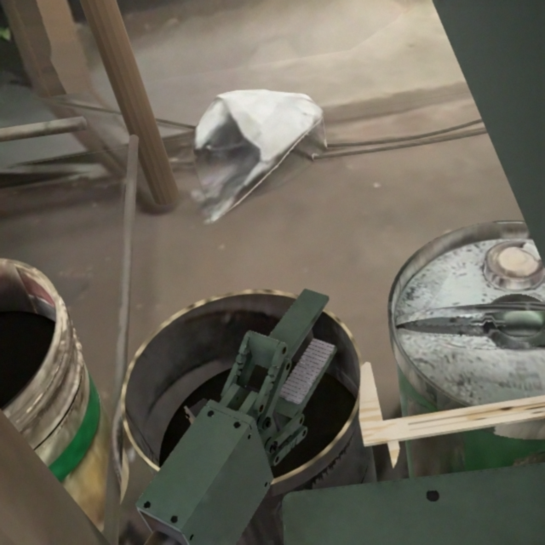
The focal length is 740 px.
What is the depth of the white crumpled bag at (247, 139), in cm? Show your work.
Real size ≈ 29.5 cm
Edge pixels: (196, 168), (315, 103)
Size in pixels = √((315 − 196)² + (168 − 103)²) = 136 px
Distance from the camera = focal length × real size ÷ size in pixels = 740 × 29.5 ÷ 136 = 160.5 cm
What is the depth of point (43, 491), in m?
0.64
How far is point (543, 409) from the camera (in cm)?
68.5
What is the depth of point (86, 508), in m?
1.03
